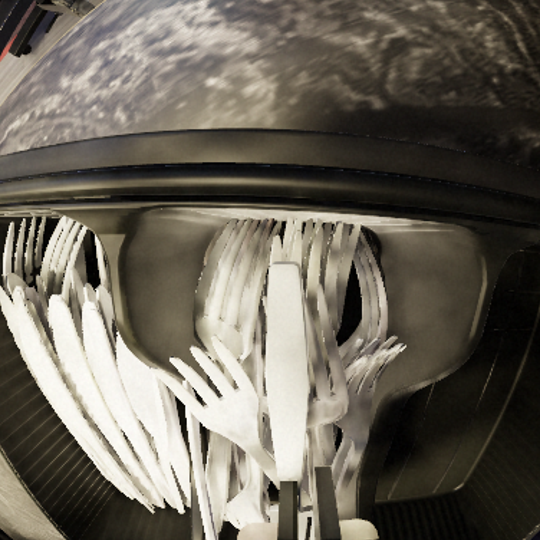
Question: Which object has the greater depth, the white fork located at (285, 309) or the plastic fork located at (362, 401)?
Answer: the plastic fork

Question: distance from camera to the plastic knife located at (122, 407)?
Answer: about 111 millimeters

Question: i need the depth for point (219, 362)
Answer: about 115 millimeters

